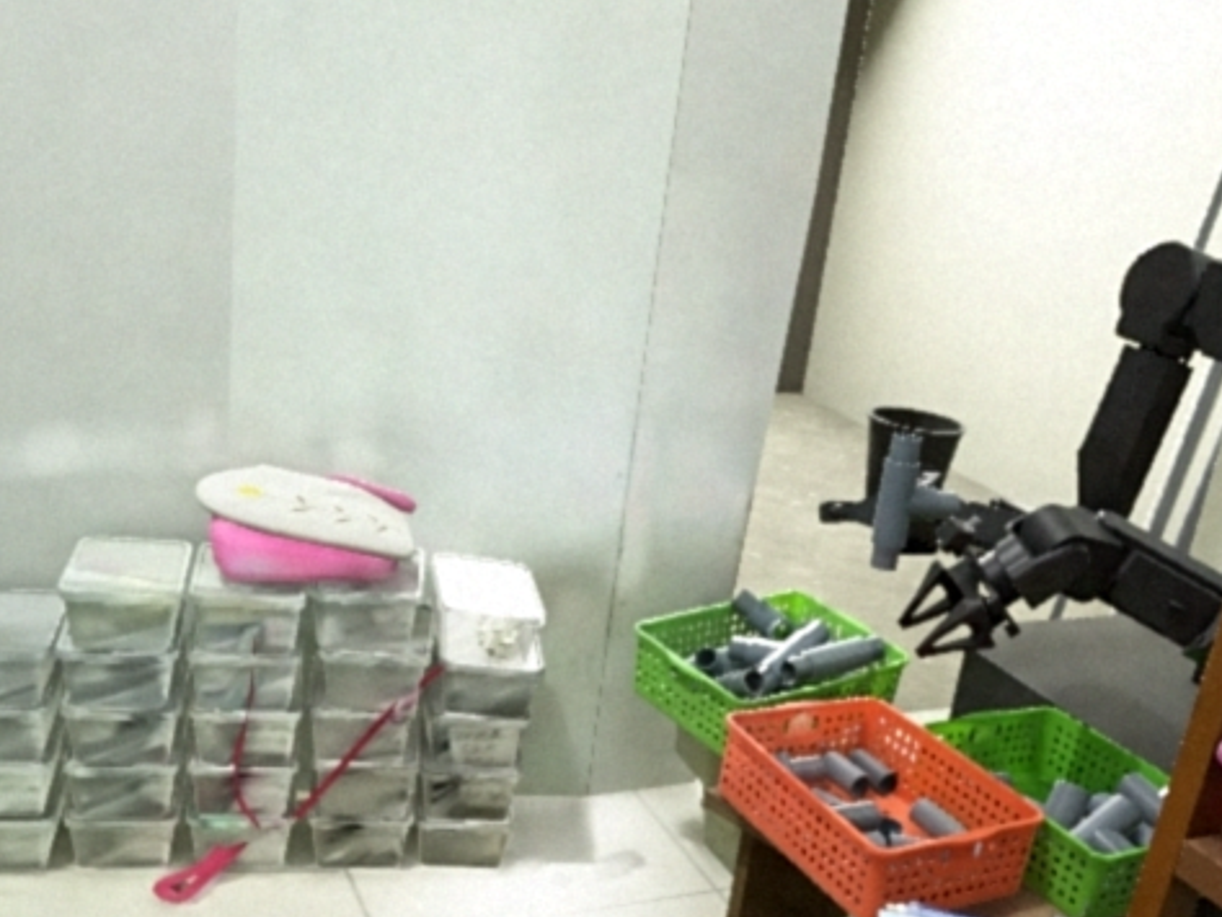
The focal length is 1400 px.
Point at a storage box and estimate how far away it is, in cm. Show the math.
Location: (220, 613)
Edges: (189, 592), (296, 623)
Size in the image = sqrt((296 - 189)^2 + (623 - 592)^2) = 111 px
Actual size: about 11.5 cm
Depth = focal length * actual size / size in the image = 1400 * 11.5 / 111 = 145.0 cm
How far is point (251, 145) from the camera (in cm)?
149.1
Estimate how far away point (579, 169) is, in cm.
157.2
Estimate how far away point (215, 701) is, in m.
1.535
